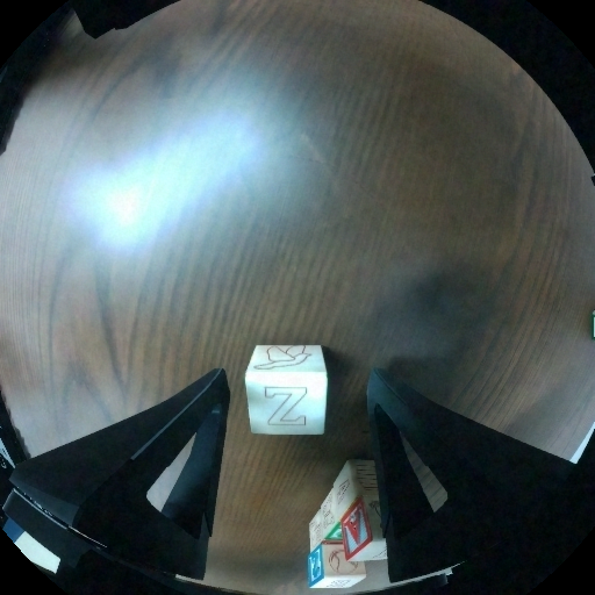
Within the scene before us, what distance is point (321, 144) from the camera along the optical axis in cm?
10.0

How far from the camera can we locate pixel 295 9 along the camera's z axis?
80 mm

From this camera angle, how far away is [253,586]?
0.670 ft

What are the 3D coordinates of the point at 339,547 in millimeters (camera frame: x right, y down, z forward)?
(28, 168, 114)

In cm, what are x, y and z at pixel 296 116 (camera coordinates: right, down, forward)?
(0.0, -8.1, 9.7)

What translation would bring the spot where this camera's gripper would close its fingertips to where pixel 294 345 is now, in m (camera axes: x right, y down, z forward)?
(-0.002, -0.011, 0.020)

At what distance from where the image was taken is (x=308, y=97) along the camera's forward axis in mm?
94

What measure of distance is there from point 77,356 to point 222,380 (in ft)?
0.39

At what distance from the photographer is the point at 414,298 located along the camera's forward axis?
114mm

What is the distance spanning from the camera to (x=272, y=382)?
3.52 inches

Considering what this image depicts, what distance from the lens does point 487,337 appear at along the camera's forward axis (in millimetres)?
119

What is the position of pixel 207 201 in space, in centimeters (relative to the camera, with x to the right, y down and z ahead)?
(-4.0, -4.3, 10.5)

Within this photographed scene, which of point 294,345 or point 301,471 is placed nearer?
point 294,345

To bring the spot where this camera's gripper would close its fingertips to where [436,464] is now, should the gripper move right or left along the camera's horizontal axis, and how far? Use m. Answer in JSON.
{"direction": "right", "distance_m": 0.028}

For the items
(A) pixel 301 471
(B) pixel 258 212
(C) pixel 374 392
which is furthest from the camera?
(A) pixel 301 471

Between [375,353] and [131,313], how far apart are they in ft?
0.41

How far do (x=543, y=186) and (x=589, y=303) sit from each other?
118mm

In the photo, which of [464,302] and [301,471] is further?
[301,471]

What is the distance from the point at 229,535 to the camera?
0.525ft

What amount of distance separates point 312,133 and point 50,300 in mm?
184

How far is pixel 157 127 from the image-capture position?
9.6cm

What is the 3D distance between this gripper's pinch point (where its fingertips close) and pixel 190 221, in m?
0.08

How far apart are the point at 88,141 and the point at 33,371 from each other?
0.18 meters

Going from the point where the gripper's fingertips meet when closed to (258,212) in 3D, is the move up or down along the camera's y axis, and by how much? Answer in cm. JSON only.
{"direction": "up", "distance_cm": 7.0}

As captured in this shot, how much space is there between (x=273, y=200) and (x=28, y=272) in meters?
0.18

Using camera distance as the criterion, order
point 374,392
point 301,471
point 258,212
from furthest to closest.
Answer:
point 301,471
point 258,212
point 374,392

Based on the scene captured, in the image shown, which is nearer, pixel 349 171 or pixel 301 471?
pixel 349 171
